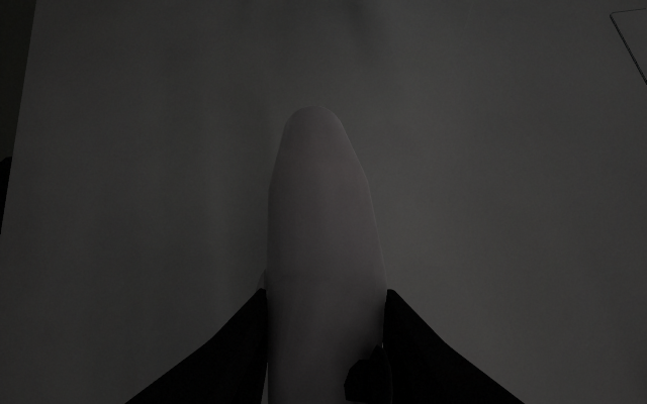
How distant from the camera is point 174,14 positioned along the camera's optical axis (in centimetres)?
33.4

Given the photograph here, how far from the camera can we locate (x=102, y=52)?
1.048ft

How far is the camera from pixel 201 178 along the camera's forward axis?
10.93 inches

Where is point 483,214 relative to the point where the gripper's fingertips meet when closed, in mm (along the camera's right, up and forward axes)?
(127, 23, 156)

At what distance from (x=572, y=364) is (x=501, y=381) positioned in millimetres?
52

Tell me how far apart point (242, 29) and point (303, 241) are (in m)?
0.306

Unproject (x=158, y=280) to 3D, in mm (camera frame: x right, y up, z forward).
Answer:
(-125, -59, 251)

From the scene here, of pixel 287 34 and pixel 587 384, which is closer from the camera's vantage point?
pixel 587 384

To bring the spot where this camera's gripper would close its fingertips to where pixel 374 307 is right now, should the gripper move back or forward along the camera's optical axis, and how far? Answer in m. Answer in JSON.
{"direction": "back", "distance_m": 0.019}

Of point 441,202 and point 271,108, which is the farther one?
point 271,108

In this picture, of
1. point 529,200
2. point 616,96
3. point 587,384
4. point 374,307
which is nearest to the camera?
point 374,307

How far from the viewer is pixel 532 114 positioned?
0.295 meters

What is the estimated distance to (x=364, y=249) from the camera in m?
0.094

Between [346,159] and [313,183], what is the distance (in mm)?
16

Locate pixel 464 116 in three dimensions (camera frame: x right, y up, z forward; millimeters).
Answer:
(125, 76, 295)

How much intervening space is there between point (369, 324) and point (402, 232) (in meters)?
0.180

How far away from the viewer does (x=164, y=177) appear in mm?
278

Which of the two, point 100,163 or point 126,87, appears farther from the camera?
point 126,87

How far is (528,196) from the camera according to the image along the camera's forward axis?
27.1 centimetres

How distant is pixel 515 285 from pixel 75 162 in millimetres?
370

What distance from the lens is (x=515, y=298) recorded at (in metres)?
0.246

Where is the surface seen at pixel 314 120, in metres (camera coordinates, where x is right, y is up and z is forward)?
(-0.003, 0.031, 0.124)

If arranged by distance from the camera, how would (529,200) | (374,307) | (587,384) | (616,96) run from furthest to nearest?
(616,96)
(529,200)
(587,384)
(374,307)

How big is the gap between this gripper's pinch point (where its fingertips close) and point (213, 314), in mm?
164

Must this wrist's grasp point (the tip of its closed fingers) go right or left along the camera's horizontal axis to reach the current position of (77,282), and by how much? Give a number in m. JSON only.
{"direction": "left", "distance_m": 0.187}

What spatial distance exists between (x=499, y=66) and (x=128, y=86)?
0.346 m

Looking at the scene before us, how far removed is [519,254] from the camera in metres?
0.256
